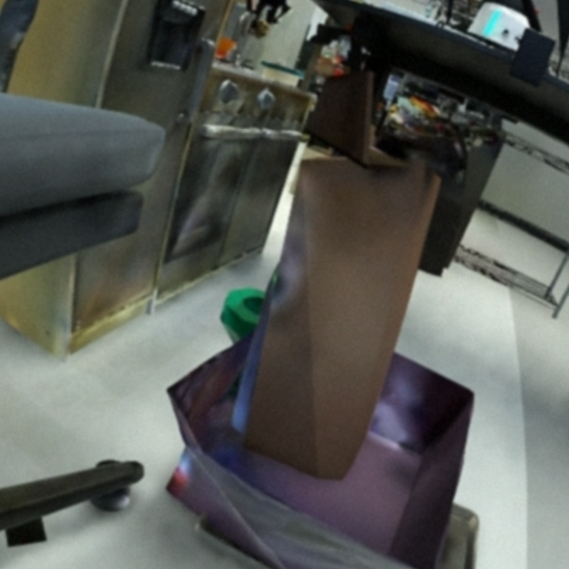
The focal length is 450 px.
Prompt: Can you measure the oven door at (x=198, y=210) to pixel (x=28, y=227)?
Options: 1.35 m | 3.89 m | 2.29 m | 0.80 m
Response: 0.80 m

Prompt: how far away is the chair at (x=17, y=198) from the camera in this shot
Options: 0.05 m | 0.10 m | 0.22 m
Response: 0.22 m

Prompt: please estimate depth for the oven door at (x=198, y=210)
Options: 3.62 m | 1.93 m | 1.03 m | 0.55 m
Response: 1.03 m

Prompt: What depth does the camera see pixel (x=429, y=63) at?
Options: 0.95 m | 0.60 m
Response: 0.95 m

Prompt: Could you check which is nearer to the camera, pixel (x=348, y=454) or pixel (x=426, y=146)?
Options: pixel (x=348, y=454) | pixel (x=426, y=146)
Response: pixel (x=348, y=454)

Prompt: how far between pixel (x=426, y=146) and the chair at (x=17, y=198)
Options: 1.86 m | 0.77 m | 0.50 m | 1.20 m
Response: 1.86 m

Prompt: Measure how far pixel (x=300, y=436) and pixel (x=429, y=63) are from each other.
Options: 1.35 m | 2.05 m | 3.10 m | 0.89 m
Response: 0.89 m

